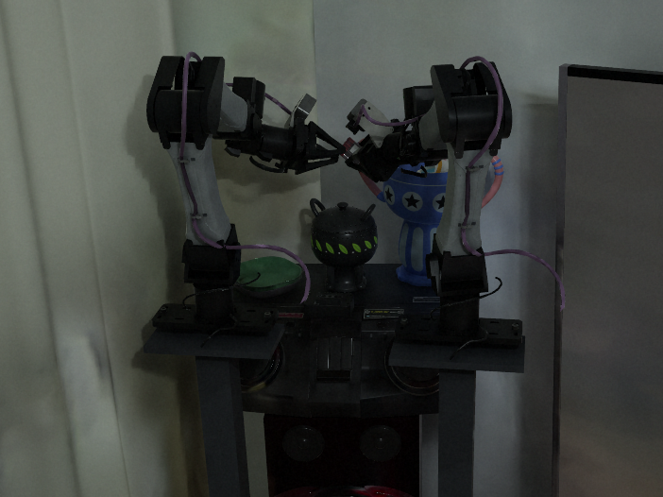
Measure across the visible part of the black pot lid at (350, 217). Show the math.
Physical size ≈ 11.4 cm
Opposite edges: (314, 214), (373, 219)
Apparent size = sqrt((373 - 314)^2 + (219 - 214)^2) = 59 px
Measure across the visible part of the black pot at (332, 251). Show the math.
Physical size ≈ 10.4 cm
Opposite edges: (318, 259), (372, 256)
Apparent size = sqrt((372 - 318)^2 + (259 - 256)^2) = 54 px
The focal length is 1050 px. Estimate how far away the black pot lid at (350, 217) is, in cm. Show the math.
Distance from the camera = focal length * physical size / apparent size = 1050 * 11.4 / 59 = 202.9 cm
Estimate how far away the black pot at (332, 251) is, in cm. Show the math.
Distance from the camera = focal length * physical size / apparent size = 1050 * 10.4 / 54 = 202.2 cm
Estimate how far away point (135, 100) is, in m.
1.685
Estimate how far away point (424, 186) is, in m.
1.949
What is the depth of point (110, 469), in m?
1.867
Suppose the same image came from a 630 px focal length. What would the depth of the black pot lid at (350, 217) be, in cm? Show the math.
Distance from the camera = focal length * physical size / apparent size = 630 * 11.4 / 59 = 121.7 cm
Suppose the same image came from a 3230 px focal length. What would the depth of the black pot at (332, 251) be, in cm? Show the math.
Distance from the camera = focal length * physical size / apparent size = 3230 * 10.4 / 54 = 622.1 cm
